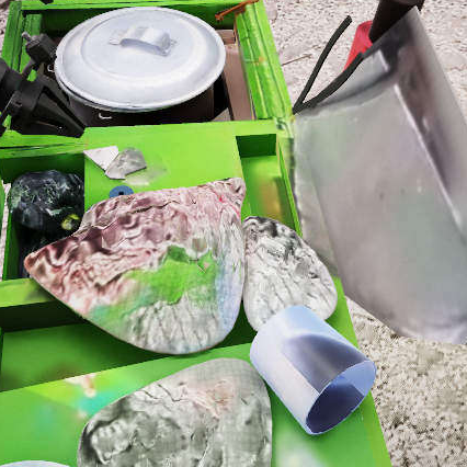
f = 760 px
Input: What would a ruler say the light blue cup is, lengthwise, in cm?
Output: 13.3
Input: How far away does the light blue cup sit from the point where this was shot, in cm?
Output: 72.1
Input: Please work out how wide the light blue cup is. In cm, please.
Output: 8.7
Input: Does a 50 cm opening suffice to grasp the crumpled red-white cloth at 145,263 across its width?
Output: yes
